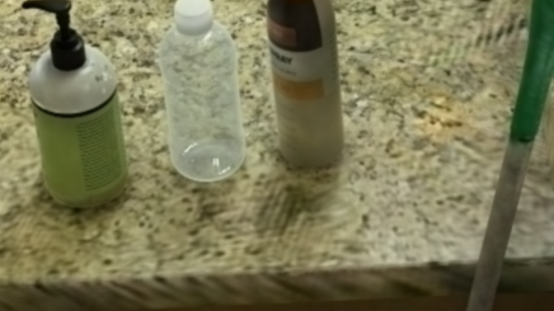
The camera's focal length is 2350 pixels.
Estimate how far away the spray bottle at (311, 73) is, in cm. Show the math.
Real size ≈ 5.2 cm
Edge pixels: (271, 77), (339, 71)
Size in pixels = √((339 - 271)² + (77 - 71)²) = 68 px
Depth = focal length × real size / size in pixels = 2350 × 5.2 / 68 = 179.7 cm
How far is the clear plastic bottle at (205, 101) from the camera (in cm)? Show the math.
Real size ≈ 5.8 cm
Edge pixels: (165, 105), (239, 98)
Size in pixels = √((239 - 165)² + (105 - 98)²) = 74 px
Depth = focal length × real size / size in pixels = 2350 × 5.8 / 74 = 184.2 cm
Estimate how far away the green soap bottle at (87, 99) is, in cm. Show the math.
Real size ≈ 6.8 cm
Edge pixels: (31, 107), (119, 95)
Size in pixels = √((119 - 31)² + (107 - 95)²) = 89 px
Depth = focal length × real size / size in pixels = 2350 × 6.8 / 89 = 179.6 cm
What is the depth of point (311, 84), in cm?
180.1
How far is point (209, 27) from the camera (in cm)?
177.7
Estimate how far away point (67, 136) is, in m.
1.794
